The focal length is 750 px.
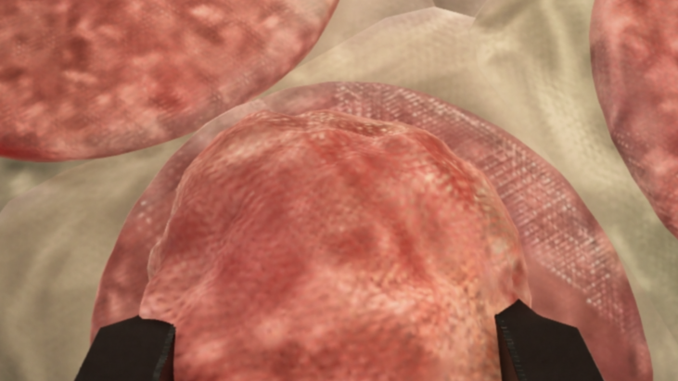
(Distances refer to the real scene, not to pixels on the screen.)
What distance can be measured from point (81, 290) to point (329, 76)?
0.09 metres

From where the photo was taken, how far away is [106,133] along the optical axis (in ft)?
0.65

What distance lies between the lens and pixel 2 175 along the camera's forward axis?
0.20 m

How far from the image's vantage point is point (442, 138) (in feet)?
0.66

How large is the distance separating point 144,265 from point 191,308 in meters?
0.06

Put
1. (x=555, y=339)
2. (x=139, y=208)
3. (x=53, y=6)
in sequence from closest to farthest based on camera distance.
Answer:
(x=555, y=339), (x=139, y=208), (x=53, y=6)

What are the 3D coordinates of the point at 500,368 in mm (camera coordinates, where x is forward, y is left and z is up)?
(126, -27, -30)

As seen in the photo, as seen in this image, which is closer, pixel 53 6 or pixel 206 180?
pixel 206 180

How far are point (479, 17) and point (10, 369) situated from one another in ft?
0.53

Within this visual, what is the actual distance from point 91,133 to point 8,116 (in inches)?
0.85

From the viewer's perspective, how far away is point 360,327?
0.393ft

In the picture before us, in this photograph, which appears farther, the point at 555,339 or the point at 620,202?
the point at 620,202

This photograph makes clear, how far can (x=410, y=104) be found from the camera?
203mm

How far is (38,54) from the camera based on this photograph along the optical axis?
0.20 meters

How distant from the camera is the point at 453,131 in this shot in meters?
0.20

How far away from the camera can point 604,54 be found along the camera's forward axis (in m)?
0.21

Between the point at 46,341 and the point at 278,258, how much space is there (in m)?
0.09

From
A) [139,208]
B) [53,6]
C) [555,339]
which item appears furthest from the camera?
[53,6]

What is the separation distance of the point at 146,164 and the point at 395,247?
0.322 feet

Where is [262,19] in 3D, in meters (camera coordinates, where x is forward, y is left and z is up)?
(0.213, 0.022, 0.049)

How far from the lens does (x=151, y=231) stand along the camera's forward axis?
0.18 metres

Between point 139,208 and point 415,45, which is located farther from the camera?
point 415,45

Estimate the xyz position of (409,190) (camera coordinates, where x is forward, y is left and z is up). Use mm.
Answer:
(130, -12, 0)
